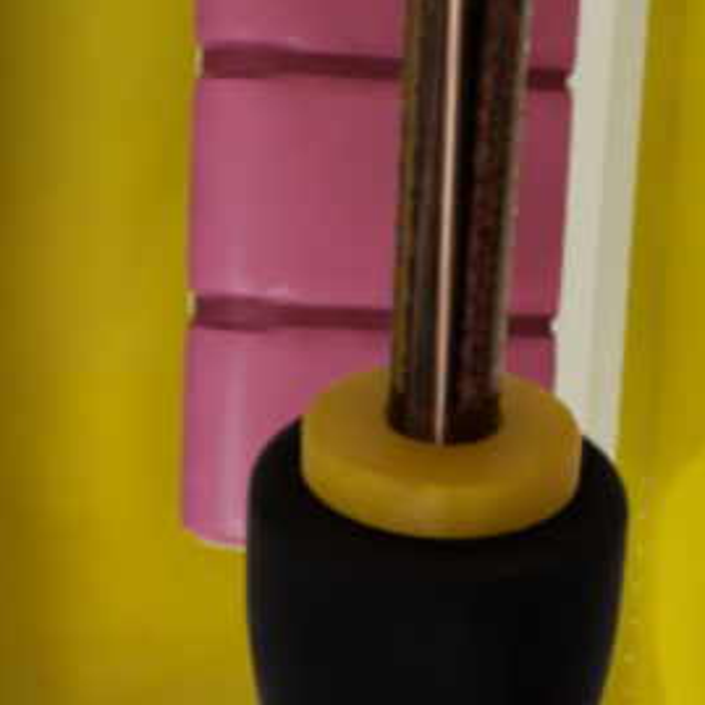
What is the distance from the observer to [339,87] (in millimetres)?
181

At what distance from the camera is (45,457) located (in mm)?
202

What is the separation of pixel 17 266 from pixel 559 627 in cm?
14.3

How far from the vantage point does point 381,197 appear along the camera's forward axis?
0.600 feet

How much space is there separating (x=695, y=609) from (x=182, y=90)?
91 mm

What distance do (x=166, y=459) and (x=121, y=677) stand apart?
3.0 centimetres

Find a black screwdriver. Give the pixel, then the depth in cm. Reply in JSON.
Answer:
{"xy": [410, 630], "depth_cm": 6.6}

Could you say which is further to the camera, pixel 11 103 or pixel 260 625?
pixel 11 103

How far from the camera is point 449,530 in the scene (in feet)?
0.222

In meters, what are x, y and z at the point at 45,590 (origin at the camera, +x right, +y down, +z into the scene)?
(-0.040, 0.031, 0.204)

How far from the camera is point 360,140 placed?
0.182 m

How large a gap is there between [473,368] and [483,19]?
1.5 centimetres

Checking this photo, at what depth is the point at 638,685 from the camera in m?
0.212

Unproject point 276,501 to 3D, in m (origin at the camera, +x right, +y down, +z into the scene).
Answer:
(-0.003, 0.007, 0.071)

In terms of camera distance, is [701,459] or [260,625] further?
[701,459]

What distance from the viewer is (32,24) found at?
0.642 feet

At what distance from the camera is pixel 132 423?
0.203 m
